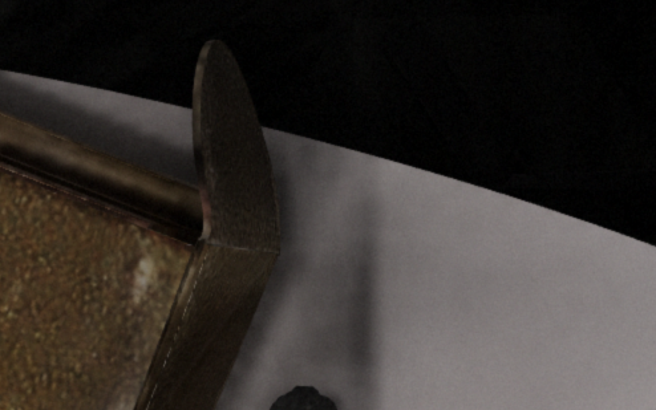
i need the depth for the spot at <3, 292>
94 mm
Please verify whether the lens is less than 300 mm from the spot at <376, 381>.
yes
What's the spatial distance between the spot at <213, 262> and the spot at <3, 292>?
34 mm
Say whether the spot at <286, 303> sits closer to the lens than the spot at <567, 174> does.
yes
